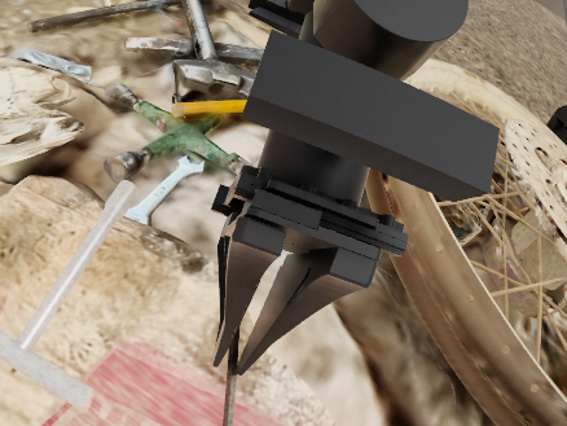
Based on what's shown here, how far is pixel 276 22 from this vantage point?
0.754 meters

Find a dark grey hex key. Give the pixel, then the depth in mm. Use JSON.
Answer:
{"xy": [233, 348], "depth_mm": 278}

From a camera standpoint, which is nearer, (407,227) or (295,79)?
(295,79)

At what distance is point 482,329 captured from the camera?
11.87 inches

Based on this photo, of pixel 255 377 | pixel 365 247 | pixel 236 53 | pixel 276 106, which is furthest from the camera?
pixel 236 53

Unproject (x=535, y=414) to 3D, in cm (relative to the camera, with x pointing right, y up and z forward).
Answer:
(18.7, -14.1, 29.0)

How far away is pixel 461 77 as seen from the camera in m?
0.565

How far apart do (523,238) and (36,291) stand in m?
0.444

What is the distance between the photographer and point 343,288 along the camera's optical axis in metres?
0.207

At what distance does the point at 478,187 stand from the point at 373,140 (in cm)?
4.2

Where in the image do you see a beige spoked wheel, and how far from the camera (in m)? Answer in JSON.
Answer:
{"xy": [479, 351], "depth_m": 0.302}

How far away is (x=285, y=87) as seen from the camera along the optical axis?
0.482 ft

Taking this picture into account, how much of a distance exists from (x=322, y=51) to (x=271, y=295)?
16.3 cm

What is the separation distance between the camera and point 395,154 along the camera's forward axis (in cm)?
15.5

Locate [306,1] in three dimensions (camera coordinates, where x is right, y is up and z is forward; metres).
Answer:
(0.018, 0.124, 0.264)

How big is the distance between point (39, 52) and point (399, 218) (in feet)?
1.466

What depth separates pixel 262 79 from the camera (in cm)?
14.6

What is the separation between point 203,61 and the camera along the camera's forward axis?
500mm

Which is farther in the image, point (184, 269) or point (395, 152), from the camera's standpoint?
point (184, 269)
